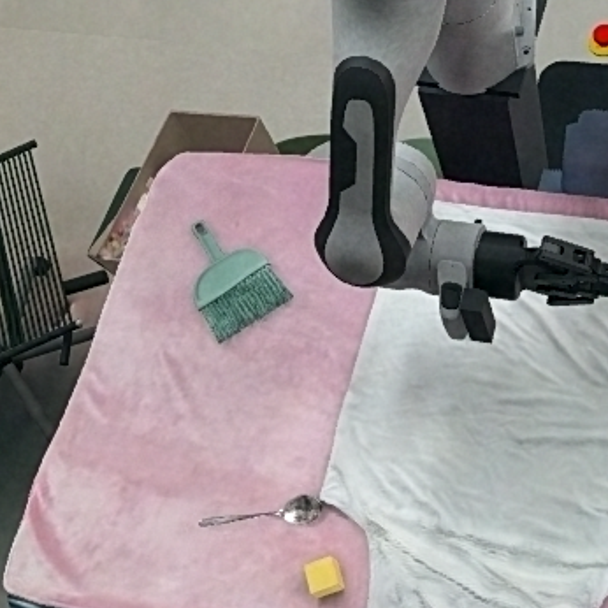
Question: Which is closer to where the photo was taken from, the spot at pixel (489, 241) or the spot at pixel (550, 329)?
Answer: spot at pixel (489, 241)

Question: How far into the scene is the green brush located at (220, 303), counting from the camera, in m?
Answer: 1.46

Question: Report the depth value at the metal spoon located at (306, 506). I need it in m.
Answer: 1.31

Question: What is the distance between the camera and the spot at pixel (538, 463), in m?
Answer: 1.25

